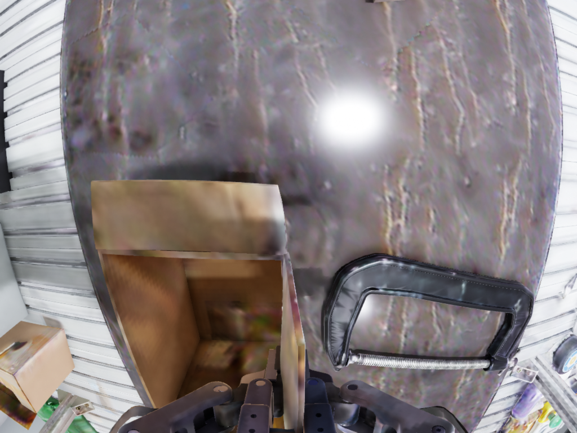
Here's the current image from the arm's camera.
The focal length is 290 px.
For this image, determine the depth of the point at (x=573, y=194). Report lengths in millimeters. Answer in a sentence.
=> The point at (x=573, y=194) sits 256 millimeters from the camera.
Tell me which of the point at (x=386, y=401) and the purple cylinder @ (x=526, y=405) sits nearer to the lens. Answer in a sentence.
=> Checking the point at (x=386, y=401) against the purple cylinder @ (x=526, y=405), the one with less depth is the point at (x=386, y=401).
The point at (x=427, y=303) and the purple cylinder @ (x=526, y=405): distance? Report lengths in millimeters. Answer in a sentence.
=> Measured point to point, the point at (x=427, y=303) and the purple cylinder @ (x=526, y=405) are 380 millimeters apart.
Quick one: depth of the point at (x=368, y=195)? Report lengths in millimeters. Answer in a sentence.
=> The depth of the point at (x=368, y=195) is 267 millimeters.
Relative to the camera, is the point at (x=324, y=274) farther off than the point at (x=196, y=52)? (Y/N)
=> Y
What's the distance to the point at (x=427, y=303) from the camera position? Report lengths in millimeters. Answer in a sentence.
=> The distance from the camera to the point at (x=427, y=303) is 297 millimeters.
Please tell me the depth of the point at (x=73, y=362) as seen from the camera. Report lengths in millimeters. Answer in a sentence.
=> The point at (x=73, y=362) sits 366 millimeters from the camera.
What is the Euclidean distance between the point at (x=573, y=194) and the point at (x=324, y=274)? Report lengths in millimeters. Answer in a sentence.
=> The straight-line distance between the point at (x=573, y=194) and the point at (x=324, y=274) is 360 millimeters.
